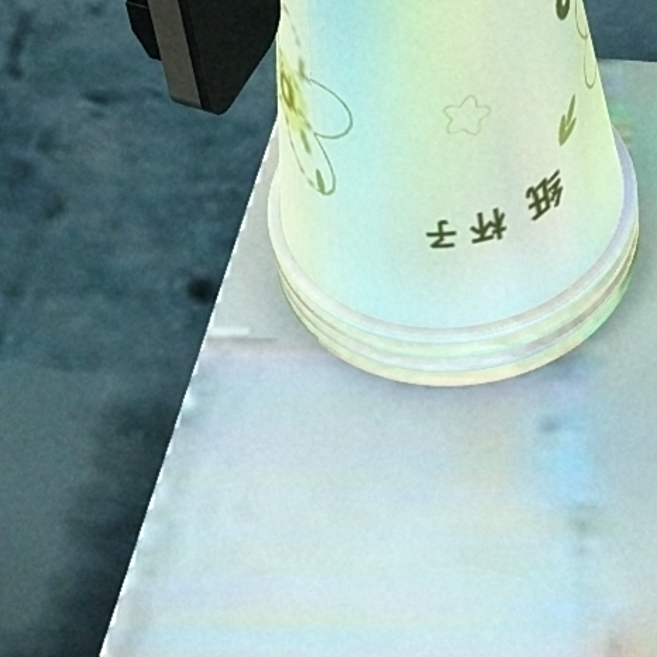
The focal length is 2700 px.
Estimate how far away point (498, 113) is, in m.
0.518
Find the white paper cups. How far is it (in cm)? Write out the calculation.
Location: (478, 47)
Edge pixels: (277, 93), (604, 98)
Size in pixels = √((604 - 277)² + (98 - 93)²) = 327 px
Actual size ≈ 6.6 cm
Depth = focal length × actual size / size in pixels = 2700 × 6.6 / 327 = 54.5 cm
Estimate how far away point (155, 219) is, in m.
0.629
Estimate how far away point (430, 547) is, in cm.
53.8
